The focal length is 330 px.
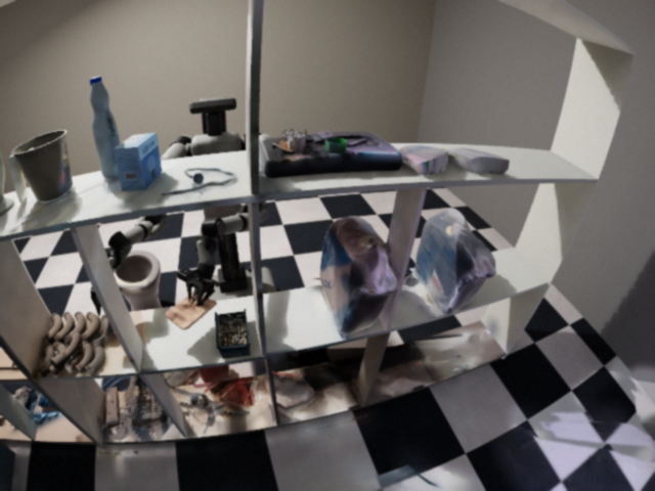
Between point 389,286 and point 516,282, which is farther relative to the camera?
point 516,282

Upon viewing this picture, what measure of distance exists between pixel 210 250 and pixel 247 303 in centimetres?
27.6

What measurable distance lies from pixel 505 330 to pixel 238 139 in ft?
5.588

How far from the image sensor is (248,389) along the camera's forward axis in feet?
4.790

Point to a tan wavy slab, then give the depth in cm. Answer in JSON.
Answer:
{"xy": [179, 311], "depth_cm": 96.3}

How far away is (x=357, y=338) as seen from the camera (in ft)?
3.570

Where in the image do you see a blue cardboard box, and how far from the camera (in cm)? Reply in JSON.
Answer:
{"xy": [140, 164], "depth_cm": 64.5}

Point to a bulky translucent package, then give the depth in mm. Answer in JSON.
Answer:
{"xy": [462, 255], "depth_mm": 1073}

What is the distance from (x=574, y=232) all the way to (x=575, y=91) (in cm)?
61.9

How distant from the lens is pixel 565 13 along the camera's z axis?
63.2 cm

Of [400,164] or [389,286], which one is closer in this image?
[400,164]

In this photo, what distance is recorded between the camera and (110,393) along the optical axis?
1299 millimetres

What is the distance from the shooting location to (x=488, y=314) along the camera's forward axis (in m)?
1.822

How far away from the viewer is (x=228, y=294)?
178.0 centimetres

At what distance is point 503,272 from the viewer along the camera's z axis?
4.617 feet

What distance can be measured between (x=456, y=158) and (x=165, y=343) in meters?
1.086

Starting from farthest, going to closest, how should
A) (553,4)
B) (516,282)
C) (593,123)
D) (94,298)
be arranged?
(516,282) → (593,123) → (94,298) → (553,4)

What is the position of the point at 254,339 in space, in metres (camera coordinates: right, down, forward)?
(-0.242, 0.309, 1.052)

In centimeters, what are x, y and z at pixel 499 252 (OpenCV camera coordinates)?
(88.0, 3.4, 154.2)

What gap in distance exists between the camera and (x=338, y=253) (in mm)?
1054
